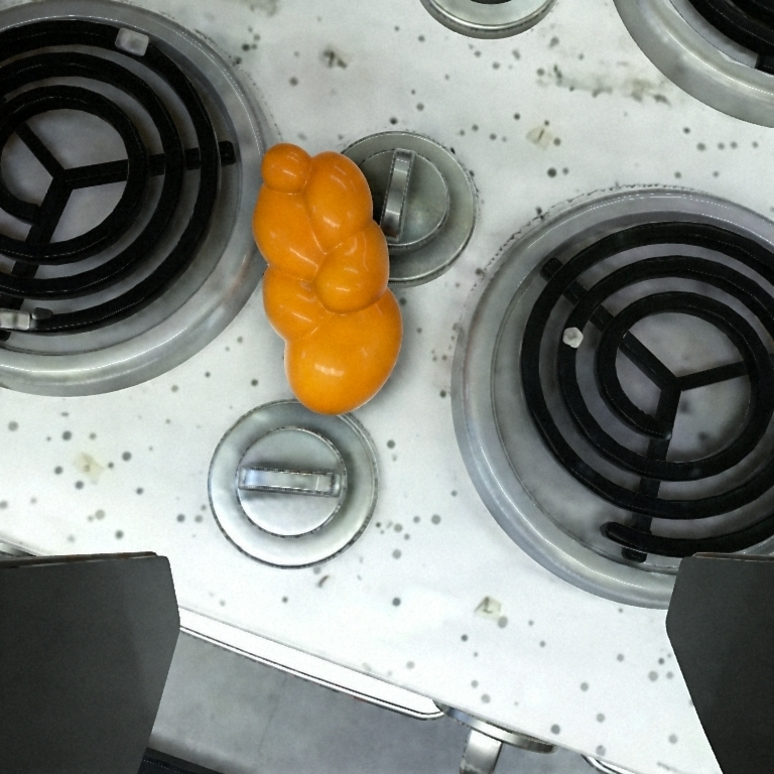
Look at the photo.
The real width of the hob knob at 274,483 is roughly 3 centimeters.
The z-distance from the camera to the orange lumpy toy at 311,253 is 24 centimeters.
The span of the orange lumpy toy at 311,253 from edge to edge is 4 centimeters.
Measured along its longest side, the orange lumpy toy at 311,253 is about 8 centimeters.
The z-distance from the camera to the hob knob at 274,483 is 23 centimeters.
